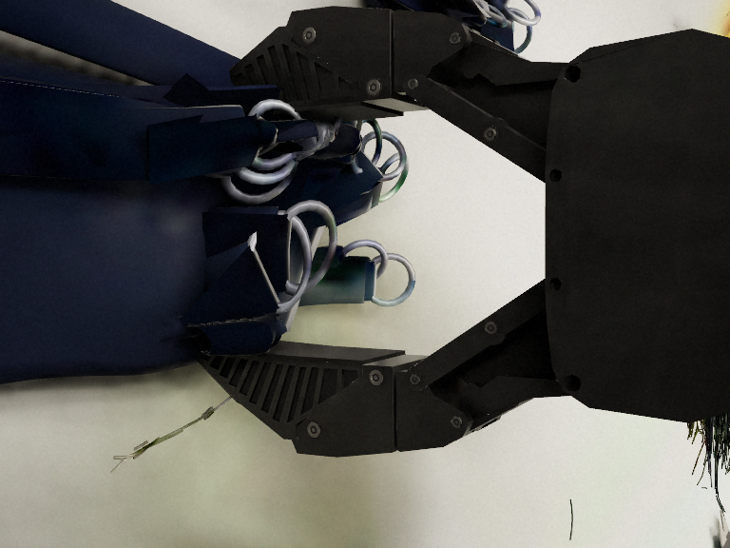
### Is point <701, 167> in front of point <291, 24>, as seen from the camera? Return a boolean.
true

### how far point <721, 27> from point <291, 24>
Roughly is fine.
about 18 in

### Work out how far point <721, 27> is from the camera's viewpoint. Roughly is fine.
about 23 in

